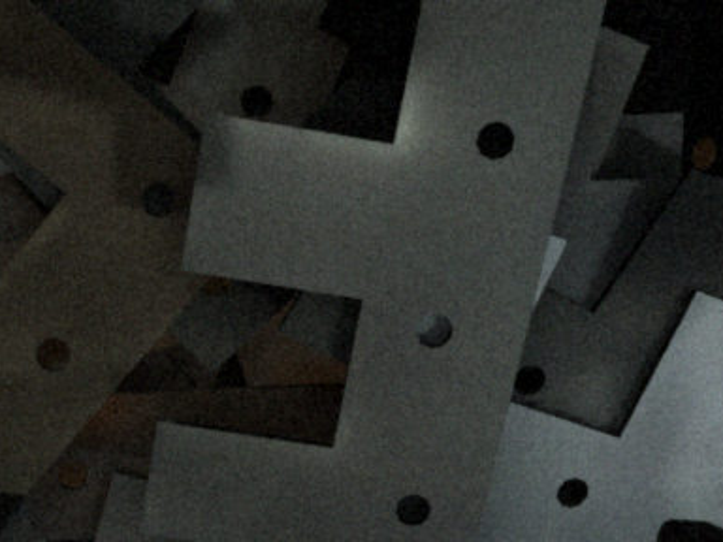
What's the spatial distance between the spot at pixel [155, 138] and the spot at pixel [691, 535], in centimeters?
9.4 centimeters

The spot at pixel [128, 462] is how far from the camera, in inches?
7.0 inches

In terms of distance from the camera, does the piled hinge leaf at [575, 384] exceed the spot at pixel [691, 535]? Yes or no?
Yes

